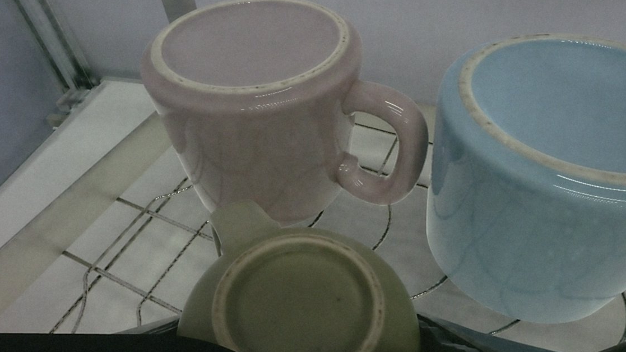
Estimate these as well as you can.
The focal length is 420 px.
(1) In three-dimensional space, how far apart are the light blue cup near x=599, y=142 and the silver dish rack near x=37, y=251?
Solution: 252 mm
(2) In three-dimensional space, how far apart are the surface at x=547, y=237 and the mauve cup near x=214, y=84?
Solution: 136 mm
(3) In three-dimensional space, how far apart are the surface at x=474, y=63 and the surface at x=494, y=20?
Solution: 202 mm
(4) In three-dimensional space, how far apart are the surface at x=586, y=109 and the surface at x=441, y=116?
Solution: 51 mm
